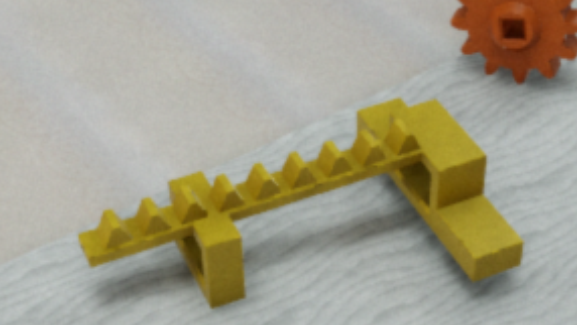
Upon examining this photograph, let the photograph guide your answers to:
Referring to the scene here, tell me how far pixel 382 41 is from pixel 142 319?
200mm

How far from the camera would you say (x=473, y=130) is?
1.609 feet

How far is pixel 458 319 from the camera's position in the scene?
0.408 m

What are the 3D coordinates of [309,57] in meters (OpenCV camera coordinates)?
(0.009, -0.044, 0.531)

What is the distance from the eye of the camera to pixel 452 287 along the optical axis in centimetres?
42.0

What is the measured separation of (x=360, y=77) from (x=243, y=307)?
150 mm

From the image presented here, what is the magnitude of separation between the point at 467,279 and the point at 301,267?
5.5 centimetres

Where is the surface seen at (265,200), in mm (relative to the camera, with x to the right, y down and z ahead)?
(-7, 12, 399)

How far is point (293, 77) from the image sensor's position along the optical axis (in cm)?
51.8

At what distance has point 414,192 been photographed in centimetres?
43.4

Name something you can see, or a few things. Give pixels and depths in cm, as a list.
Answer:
- pinion (515, 11): 49.5 cm
- yellow toy ship component (473, 235): 41.0 cm

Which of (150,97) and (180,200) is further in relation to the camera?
(150,97)

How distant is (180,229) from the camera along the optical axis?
39.1cm

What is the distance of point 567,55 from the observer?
0.500 metres

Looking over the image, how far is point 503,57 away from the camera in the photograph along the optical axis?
1.680 ft

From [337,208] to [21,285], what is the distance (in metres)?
0.115
